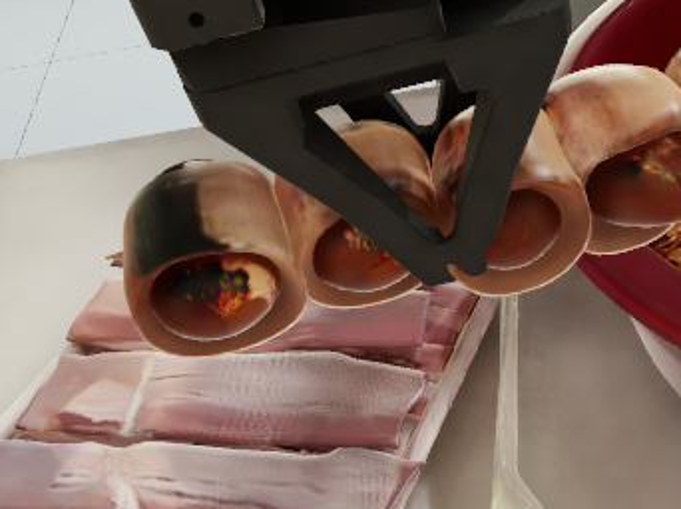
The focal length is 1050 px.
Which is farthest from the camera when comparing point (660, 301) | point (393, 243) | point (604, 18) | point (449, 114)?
point (604, 18)

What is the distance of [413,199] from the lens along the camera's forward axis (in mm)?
228

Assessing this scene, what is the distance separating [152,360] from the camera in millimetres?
419

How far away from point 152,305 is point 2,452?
198 mm

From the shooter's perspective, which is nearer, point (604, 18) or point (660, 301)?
point (660, 301)

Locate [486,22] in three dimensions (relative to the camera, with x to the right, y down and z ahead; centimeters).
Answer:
(2.4, -3.9, 17.4)

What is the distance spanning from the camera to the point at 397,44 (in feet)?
0.57

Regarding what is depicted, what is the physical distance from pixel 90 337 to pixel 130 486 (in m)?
0.09

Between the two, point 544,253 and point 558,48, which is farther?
point 544,253

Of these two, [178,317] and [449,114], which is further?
[449,114]

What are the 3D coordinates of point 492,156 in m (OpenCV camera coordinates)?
(0.030, -0.019, 0.203)

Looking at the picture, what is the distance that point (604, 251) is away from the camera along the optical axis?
0.24 metres

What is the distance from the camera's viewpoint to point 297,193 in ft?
0.77

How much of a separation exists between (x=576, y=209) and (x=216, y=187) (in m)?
0.08

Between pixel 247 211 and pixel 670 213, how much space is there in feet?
0.31

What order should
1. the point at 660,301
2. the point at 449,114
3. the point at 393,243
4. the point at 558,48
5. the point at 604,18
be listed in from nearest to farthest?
the point at 558,48
the point at 393,243
the point at 449,114
the point at 660,301
the point at 604,18

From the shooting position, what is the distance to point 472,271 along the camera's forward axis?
0.767ft

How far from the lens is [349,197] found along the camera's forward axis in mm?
211

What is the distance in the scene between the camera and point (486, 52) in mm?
176

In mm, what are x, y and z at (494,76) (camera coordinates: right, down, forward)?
(27, -31, 182)

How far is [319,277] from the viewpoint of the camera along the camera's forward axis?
0.24 metres

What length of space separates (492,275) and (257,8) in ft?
0.33

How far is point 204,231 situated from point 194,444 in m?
0.19
